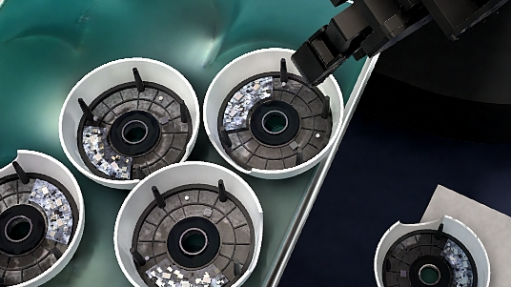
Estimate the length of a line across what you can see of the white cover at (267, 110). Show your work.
True size ≈ 12.1 cm
Edges: (215, 76), (328, 151)
Size in the image = sqrt((328 - 215)^2 + (151 - 76)^2) = 136 px
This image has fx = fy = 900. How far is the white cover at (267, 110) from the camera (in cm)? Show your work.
Distance from the camera = focal length * true size / size in the image = 900 * 12.1 / 136 = 80.1 cm
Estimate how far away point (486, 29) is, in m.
1.40
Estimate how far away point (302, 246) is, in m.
1.51
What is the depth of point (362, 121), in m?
1.62
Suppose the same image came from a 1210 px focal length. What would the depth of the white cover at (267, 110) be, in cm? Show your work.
Distance from the camera = focal length * true size / size in the image = 1210 * 12.1 / 136 = 107.7 cm
